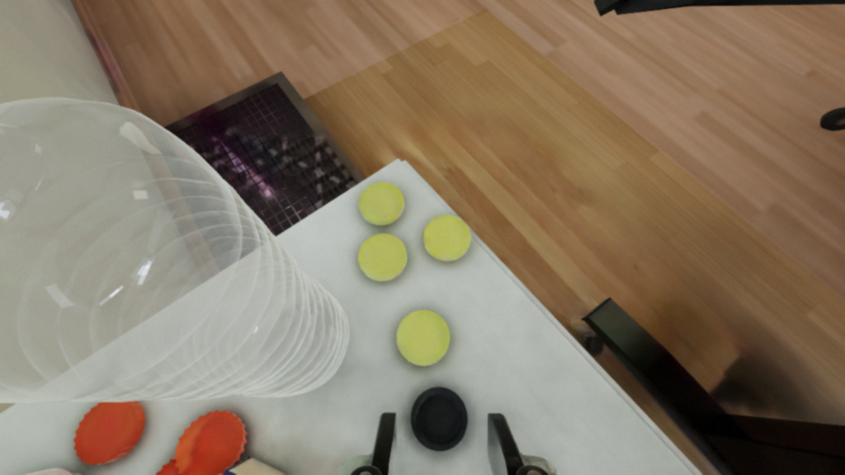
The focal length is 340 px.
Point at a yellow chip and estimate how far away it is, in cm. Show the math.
Location: (425, 340)
Endpoints: (422, 310), (422, 365)
Size in the image = 365 − 310 = 55 px
Physical size ≈ 3.2 cm
Distance from the camera = focal length × physical size ÷ size in the image = 340 × 3.2 ÷ 55 = 19.8 cm
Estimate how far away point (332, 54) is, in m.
1.20
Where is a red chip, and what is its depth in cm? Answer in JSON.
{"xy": [113, 430], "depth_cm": 18.6}
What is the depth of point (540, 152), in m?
1.02
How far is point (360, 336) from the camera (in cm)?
21.2
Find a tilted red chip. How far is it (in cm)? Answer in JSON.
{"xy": [208, 441], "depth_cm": 18.0}
